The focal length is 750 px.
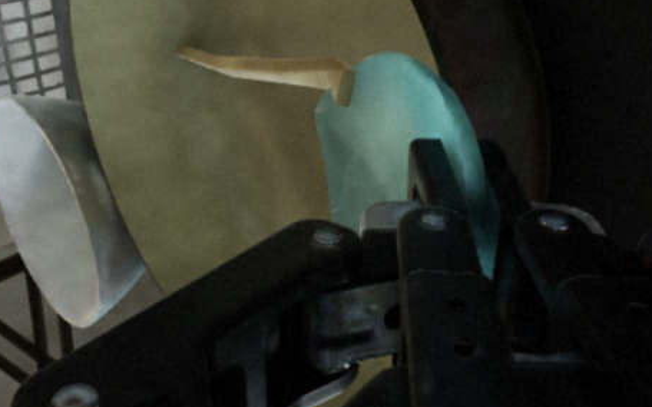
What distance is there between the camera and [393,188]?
0.676 ft

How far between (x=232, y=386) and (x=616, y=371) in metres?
0.05

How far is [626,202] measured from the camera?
0.27 meters

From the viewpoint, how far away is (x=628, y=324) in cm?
9.2

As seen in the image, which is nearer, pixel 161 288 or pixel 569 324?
pixel 569 324

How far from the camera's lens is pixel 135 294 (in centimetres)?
158.9

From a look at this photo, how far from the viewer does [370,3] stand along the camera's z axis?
1.050ft

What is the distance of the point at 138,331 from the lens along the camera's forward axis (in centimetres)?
9.6

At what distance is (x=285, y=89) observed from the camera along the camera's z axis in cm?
38.5

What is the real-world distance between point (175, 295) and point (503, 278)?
0.06 meters

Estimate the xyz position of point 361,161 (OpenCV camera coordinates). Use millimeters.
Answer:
(11, -13, 228)

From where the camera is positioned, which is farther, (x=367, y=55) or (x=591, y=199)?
(x=367, y=55)

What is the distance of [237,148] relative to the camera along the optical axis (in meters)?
0.44

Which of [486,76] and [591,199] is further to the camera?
[591,199]

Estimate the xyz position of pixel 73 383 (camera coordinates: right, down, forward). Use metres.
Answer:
(-0.029, 0.021, 0.087)

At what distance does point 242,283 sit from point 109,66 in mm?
342

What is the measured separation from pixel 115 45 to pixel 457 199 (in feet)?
1.06
